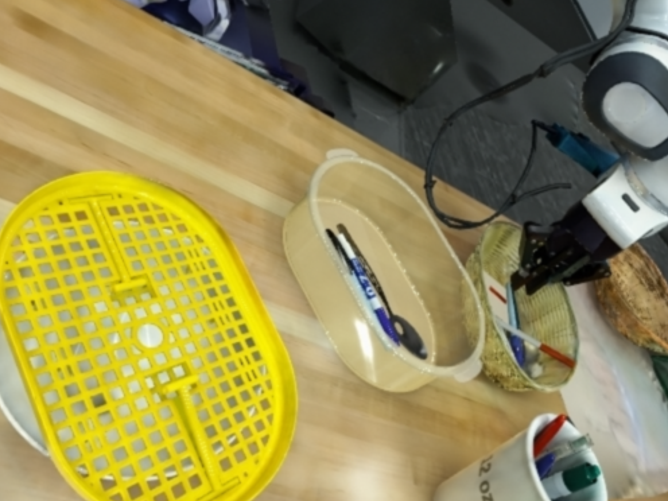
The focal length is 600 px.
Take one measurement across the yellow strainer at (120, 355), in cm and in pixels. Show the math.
Real span: about 15.6 cm
Edges: (25, 390), (263, 303)
Span in the image = sqrt((263 - 25)^2 + (390 - 303)^2) = 253 px
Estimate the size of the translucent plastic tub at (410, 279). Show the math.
Real span: about 23.2 cm
Edges: (315, 168), (440, 377)
Span in the image = sqrt((440 - 315)^2 + (377 - 168)^2) = 244 px
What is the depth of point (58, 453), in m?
0.315
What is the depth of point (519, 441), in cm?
48.8
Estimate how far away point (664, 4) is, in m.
0.628
